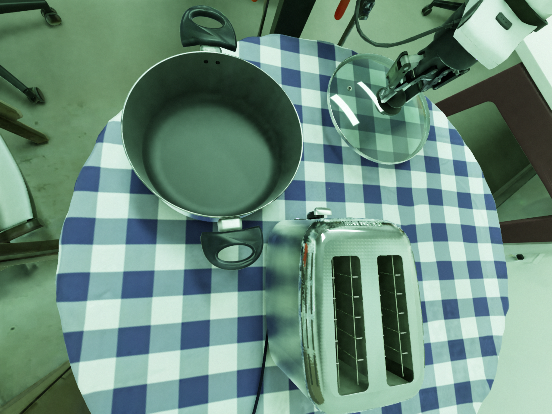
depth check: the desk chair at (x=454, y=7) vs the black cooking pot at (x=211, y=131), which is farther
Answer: the desk chair
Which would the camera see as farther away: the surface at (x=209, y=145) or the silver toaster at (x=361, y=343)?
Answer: the surface at (x=209, y=145)
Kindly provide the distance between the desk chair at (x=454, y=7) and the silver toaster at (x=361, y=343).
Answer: 95.0 inches
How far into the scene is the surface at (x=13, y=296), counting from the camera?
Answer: 35.9 inches
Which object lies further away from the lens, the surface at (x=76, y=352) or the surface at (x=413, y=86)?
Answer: the surface at (x=413, y=86)
